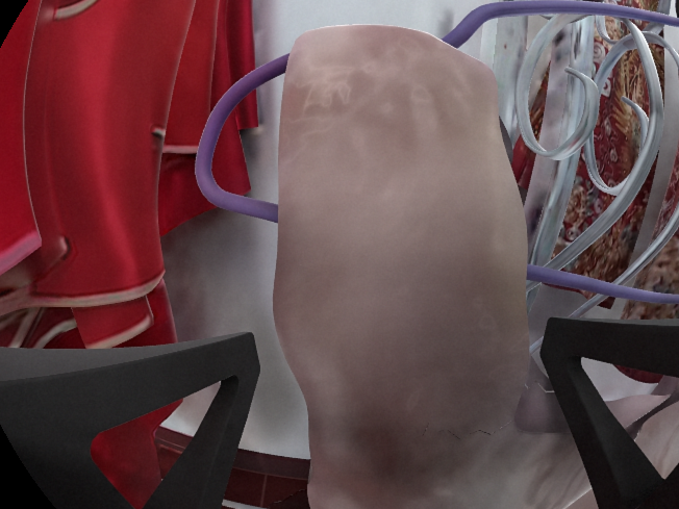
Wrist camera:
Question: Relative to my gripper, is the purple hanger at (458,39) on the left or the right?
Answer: right

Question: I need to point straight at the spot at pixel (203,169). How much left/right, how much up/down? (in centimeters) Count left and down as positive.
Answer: (6, -5)

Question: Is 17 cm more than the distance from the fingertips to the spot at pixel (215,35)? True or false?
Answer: False

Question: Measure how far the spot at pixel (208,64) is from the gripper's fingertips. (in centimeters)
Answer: 34

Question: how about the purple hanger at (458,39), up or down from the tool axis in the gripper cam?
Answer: up

